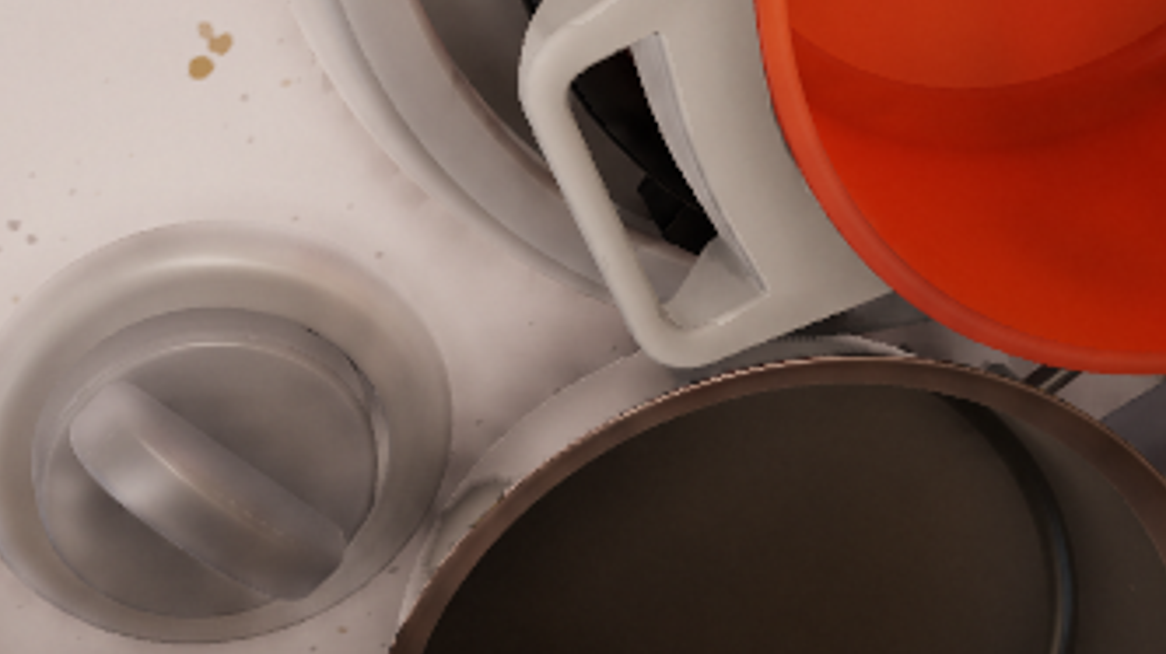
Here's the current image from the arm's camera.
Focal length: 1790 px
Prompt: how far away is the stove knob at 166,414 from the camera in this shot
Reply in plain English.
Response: 18 cm.

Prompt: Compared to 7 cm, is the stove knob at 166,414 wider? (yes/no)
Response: no

